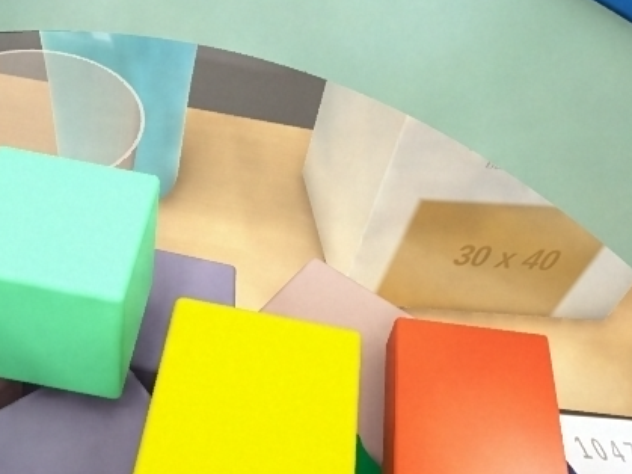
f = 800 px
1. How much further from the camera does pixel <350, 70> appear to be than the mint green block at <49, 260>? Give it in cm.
Looks like 6.6 cm.
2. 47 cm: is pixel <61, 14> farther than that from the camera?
No.
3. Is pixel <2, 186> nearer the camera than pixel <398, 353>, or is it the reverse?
That's pixel <2, 186>.
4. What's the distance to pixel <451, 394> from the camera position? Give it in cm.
The camera is 16.8 cm from pixel <451, 394>.
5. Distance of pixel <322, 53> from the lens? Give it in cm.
That's 20.7 cm.
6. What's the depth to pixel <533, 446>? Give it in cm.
I'd estimate 16.1 cm.
